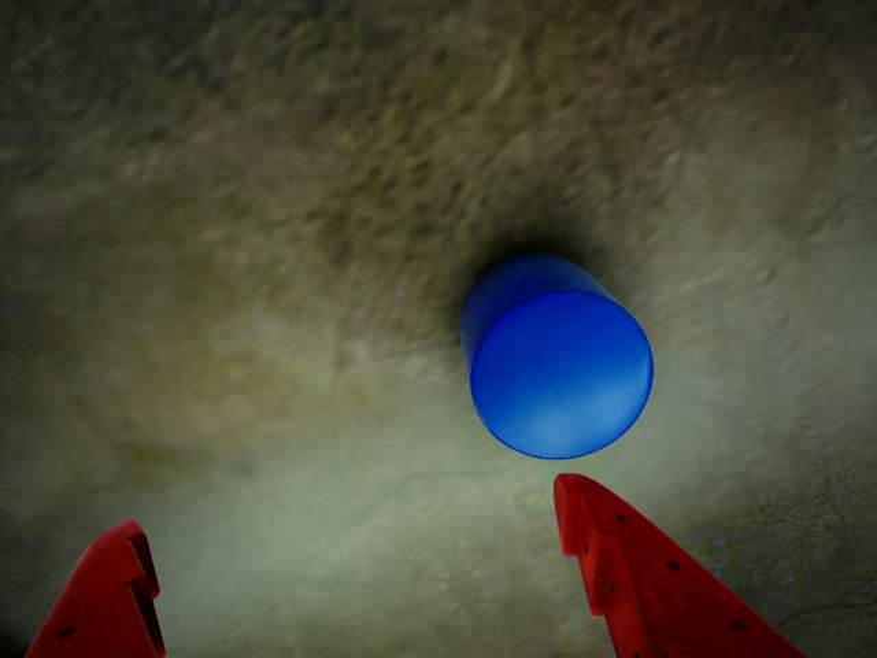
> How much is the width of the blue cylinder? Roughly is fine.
approx. 5 centimetres
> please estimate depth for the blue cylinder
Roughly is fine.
approx. 13 centimetres
